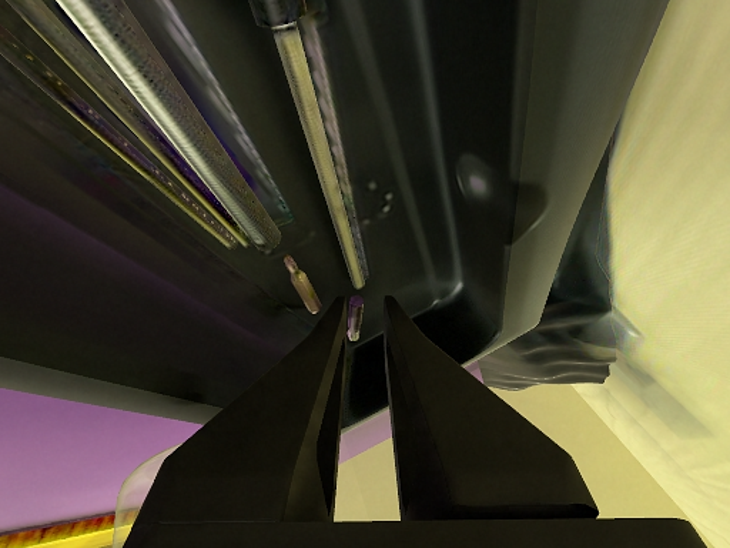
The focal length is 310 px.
The distance from the camera to the thin metal rod at pixel (301, 83) is 5.6 centimetres.
The z-distance from the camera to the surface at (297, 153) is 7.2 centimetres.
The distance between the camera and the surface at (284, 340) comes out to 12.5 centimetres.
